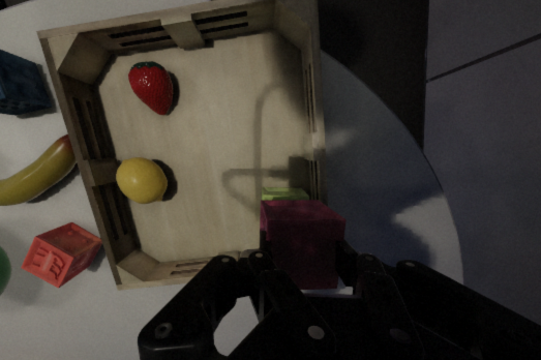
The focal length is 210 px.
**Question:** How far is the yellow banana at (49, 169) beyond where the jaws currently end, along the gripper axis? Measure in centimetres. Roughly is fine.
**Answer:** About 10 cm

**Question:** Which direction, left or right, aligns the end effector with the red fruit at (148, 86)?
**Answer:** Left

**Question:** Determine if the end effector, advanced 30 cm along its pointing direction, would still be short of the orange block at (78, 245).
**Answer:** Nope

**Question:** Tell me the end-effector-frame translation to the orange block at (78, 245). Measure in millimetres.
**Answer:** 281 mm to the left, 60 mm down, 106 mm forward

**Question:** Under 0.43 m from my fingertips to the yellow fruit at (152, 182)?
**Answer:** Yep

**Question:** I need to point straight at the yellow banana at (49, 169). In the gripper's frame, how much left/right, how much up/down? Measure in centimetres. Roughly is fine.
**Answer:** 30 cm to the left, 4 cm up

